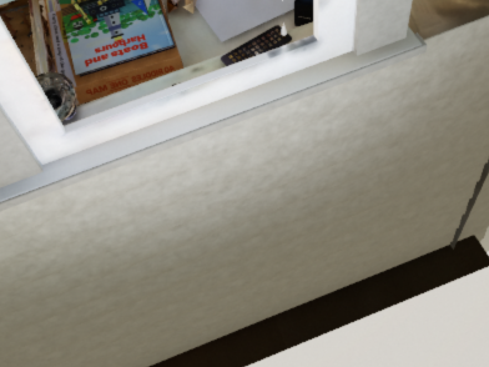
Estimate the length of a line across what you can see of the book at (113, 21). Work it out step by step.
Actual size ≈ 20.2 cm
Edges: (67, 35), (160, 7)
Size in the image = √((160 − 67)² + (35 − 7)²) = 97 px
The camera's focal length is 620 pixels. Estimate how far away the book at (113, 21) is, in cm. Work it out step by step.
Depth = focal length × actual size / size in the image = 620 × 20.2 / 97 = 129.1 cm
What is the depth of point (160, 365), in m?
2.02
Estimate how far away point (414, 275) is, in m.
2.08
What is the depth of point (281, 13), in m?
1.33
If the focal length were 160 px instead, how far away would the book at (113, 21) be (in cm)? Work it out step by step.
Depth = focal length × actual size / size in the image = 160 × 20.2 / 97 = 33.3 cm
